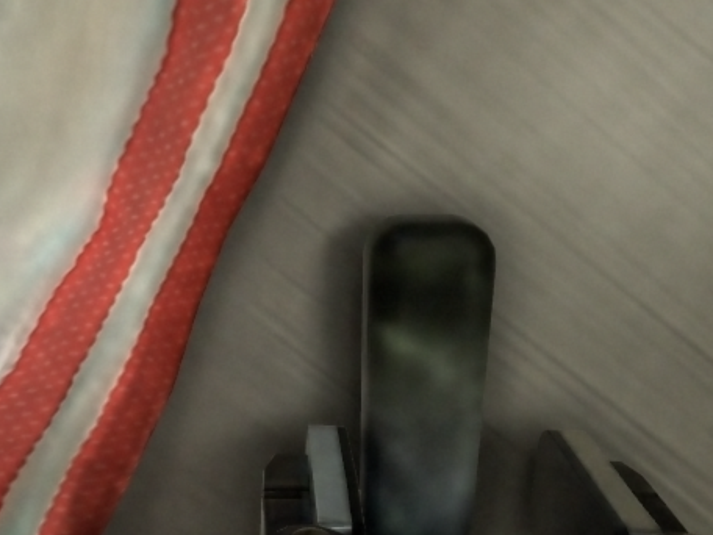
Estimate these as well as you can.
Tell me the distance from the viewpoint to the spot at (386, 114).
0.160 metres.

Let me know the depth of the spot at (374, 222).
0.163 metres.

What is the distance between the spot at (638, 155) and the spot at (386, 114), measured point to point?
0.041 metres.

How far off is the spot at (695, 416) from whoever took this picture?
0.177 metres.

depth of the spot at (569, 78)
0.162 metres.

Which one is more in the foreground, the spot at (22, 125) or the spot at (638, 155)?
The spot at (22, 125).

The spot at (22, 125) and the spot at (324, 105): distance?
0.048 metres.

